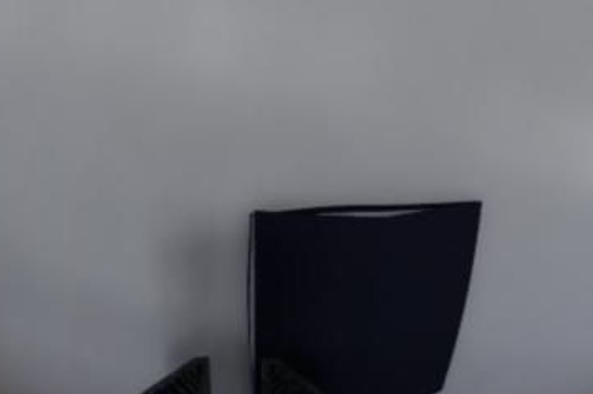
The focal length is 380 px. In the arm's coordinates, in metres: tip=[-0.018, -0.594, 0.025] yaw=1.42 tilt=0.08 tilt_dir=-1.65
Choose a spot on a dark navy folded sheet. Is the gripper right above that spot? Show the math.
Dark navy folded sheet: at (393, 265)
Going straight down, the gripper lands at: (257, 331)
Gap right in the image ≈ 0.051 m
Gap up in the image ≈ 0.037 m
Image right, in the arm's axes = (cos(yaw), sin(yaw)) = (cos(1.42), sin(1.42)) = (0.150, 0.989)
Image up, in the arm's axes = (-sin(yaw), cos(yaw)) = (-0.989, 0.150)
Move = gap right * image right + gap up * image up = 0.051 * (0.150, 0.989) + 0.037 * (-0.989, 0.150) = (-0.029, 0.056) m
Target = tip + move = (-0.018, -0.594) + (-0.029, 0.056) = (-0.047, -0.538) m
Distance to move = sqrt((-0.029)^2 + 0.056^2) = 0.063 m
Lined up (within 0.02 m)? 0.063 >= 0.02, so no
